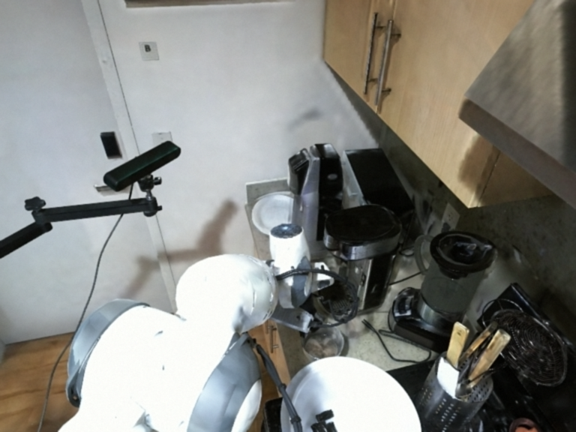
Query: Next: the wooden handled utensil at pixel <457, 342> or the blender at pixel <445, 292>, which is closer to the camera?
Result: the wooden handled utensil
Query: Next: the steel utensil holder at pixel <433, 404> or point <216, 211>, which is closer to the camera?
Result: the steel utensil holder at pixel <433, 404>
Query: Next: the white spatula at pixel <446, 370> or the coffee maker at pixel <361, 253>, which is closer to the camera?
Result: the white spatula
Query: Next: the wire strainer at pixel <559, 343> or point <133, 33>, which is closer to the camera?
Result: the wire strainer at pixel <559, 343>
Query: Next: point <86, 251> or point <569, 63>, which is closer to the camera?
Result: point <569, 63>
